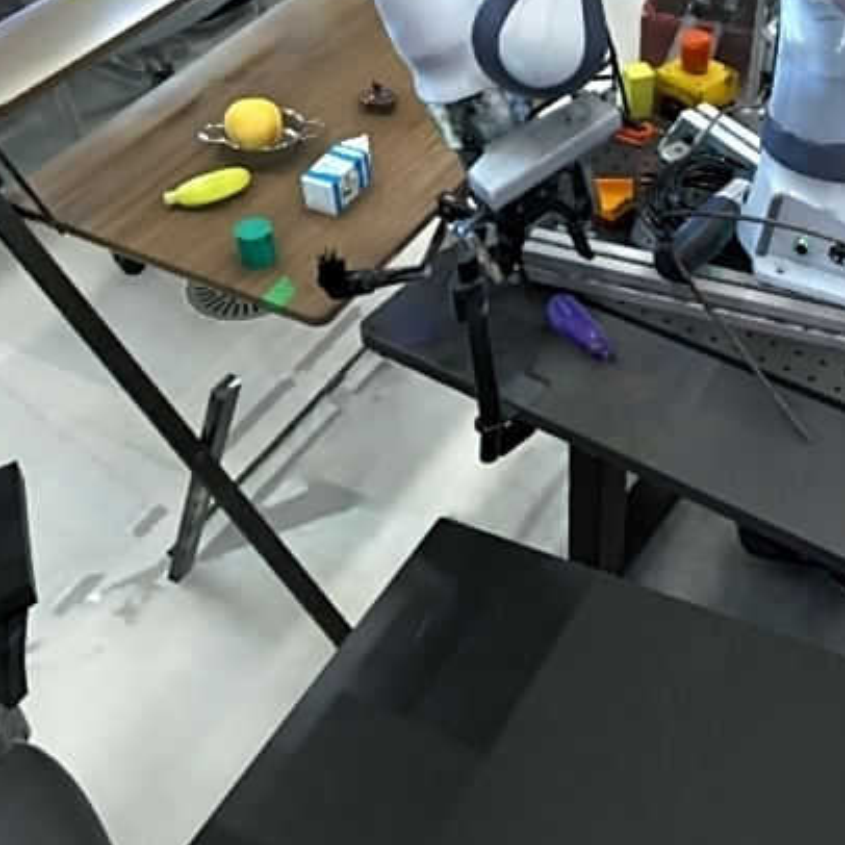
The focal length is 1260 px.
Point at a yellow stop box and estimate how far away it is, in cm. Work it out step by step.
Position in the image: (689, 71)
Opposite edges: (653, 74), (738, 79)
Span in pixels = √((738 − 653)² + (79 − 74)²) = 85 px
Actual span ≈ 10.2 cm
Depth = focal length × actual span ÷ span in pixels = 1260 × 10.2 ÷ 85 = 151.2 cm
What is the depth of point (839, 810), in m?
0.890
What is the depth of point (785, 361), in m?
1.198
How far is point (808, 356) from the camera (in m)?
1.203
